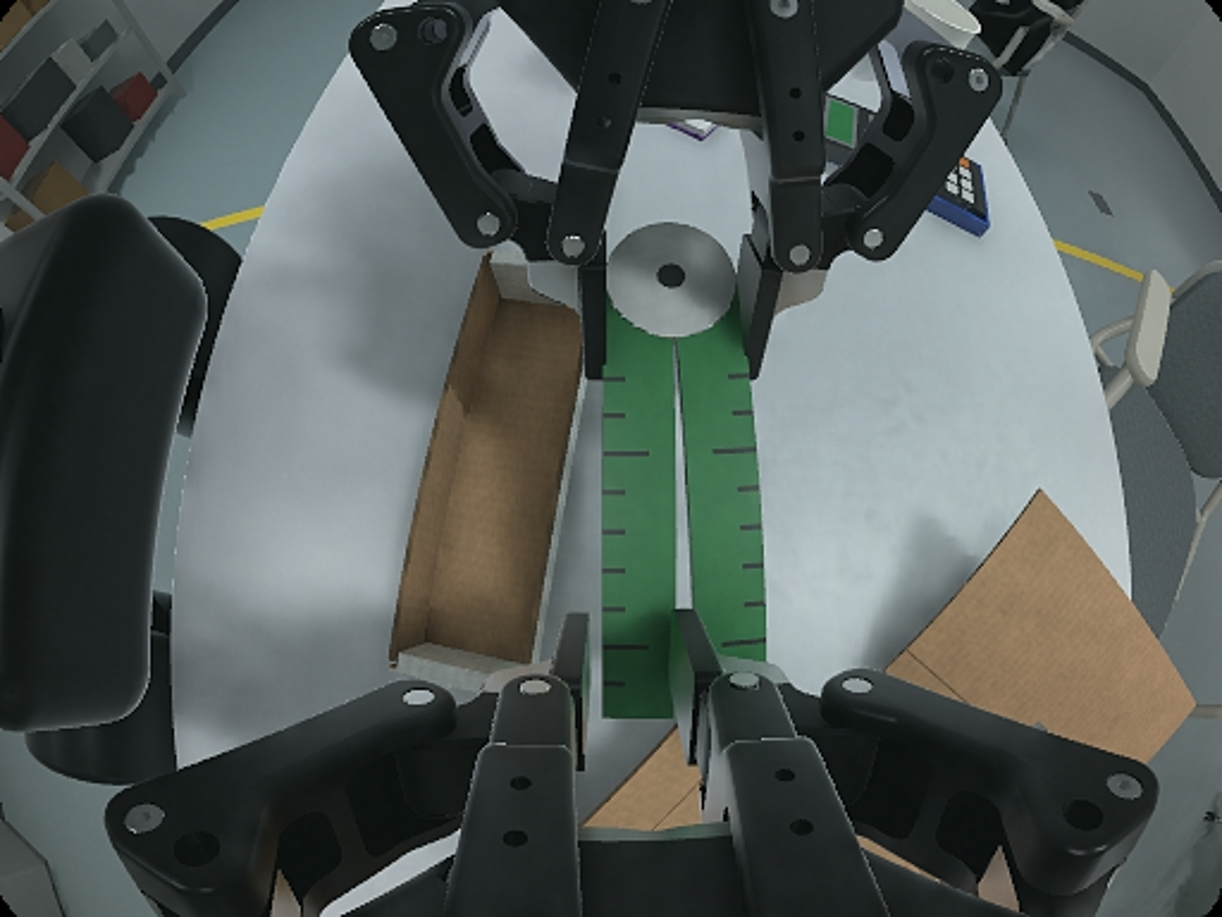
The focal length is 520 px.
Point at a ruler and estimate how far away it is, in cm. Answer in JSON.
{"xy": [652, 311], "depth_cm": 13.7}
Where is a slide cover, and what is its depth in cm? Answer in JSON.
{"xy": [946, 211], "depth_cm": 26.8}
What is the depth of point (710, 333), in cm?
13.6
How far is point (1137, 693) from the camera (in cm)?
14.7
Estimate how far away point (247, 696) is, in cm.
20.3
